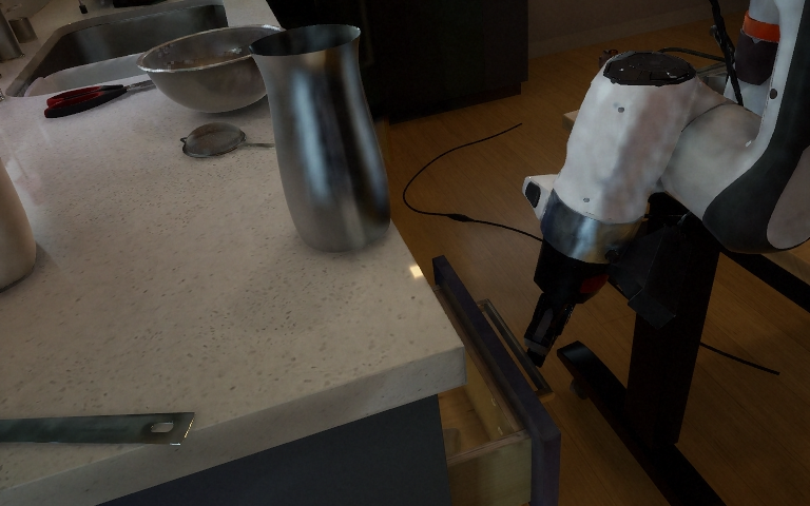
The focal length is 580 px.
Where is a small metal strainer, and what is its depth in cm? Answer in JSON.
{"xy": [222, 136], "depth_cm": 66.3}
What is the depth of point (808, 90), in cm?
39.4
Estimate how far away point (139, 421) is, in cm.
34.4
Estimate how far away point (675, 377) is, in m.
0.996
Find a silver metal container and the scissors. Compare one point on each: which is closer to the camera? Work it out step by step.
Silver metal container: pixel (334, 180), depth ≈ 42.7 cm
Scissors: pixel (63, 109), depth ≈ 84.3 cm
Compare the depths: 42.7 < 84.3
Closer to the camera: silver metal container
